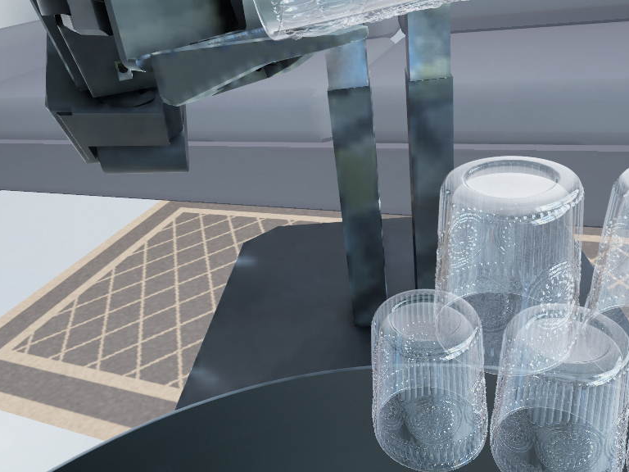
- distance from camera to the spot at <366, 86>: 24.7 inches
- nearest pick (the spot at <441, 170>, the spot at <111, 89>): The spot at <111, 89>
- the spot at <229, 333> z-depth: 32.4 inches
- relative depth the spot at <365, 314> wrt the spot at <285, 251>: -9.4 inches
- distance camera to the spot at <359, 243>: 28.8 inches
